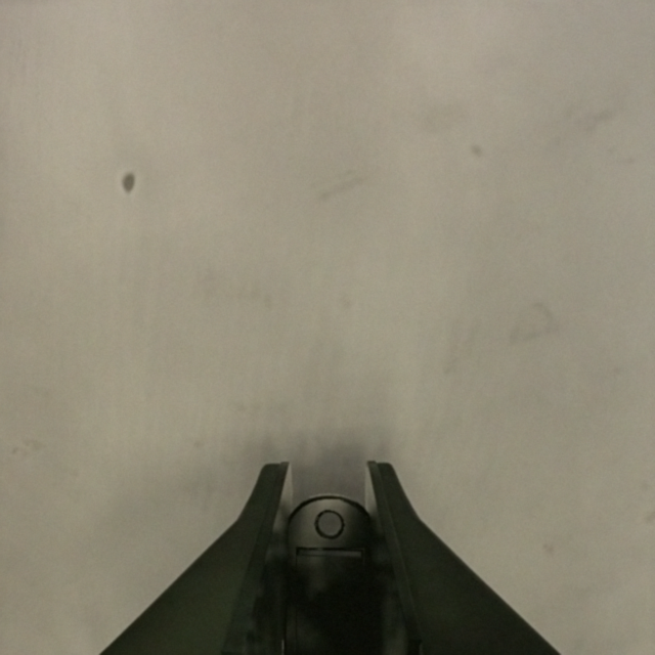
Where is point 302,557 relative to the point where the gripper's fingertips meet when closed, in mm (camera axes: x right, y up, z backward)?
(-7, -7, 11)

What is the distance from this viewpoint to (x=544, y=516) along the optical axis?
0.597ft

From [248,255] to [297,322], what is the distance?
2.2 cm

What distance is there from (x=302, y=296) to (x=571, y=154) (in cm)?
7.7

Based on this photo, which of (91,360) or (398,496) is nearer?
(398,496)

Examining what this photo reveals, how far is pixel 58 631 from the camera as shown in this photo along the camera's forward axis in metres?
0.191

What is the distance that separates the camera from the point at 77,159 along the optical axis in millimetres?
147

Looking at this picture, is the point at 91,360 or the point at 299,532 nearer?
the point at 299,532

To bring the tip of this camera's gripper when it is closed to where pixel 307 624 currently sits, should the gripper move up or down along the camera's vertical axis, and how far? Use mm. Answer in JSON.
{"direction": "down", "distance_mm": 22}

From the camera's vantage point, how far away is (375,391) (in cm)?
16.8

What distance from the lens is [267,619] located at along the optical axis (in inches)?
4.28

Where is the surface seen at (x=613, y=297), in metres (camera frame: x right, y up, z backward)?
(0.077, 0.008, -0.161)

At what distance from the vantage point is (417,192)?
152 millimetres

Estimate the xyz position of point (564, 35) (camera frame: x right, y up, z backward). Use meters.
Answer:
(0.056, 0.069, -0.141)

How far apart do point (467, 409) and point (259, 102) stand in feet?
0.326

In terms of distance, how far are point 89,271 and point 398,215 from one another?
81mm

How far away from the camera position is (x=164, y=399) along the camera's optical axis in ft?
0.549

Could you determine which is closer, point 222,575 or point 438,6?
point 222,575

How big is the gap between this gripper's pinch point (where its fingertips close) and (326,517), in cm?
3.0

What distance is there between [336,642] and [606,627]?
108 mm

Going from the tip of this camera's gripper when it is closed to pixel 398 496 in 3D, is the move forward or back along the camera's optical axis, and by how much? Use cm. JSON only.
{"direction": "back", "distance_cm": 2.2}

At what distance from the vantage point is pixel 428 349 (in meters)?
0.165

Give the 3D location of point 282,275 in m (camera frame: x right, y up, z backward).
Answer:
(-0.012, 0.014, -0.157)

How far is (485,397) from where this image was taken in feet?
0.556

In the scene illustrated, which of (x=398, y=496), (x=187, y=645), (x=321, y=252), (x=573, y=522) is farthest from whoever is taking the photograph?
(x=573, y=522)

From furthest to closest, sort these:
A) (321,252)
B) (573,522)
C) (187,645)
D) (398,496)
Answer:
(573,522) > (321,252) > (398,496) > (187,645)

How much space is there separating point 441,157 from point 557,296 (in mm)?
49
